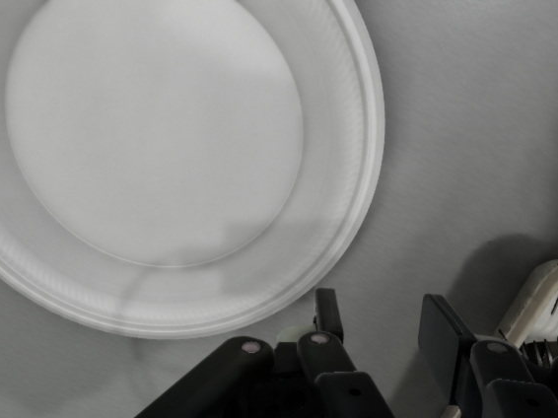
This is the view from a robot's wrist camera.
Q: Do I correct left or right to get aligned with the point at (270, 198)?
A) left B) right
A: A
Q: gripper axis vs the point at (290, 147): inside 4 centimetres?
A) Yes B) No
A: B
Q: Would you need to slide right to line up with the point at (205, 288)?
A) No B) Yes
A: A
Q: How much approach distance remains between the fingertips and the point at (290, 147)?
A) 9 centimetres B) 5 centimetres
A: A
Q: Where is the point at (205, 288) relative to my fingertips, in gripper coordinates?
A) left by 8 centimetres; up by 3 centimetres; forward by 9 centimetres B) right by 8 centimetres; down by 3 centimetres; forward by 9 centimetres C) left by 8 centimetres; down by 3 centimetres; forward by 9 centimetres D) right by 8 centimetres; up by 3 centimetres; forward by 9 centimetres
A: C
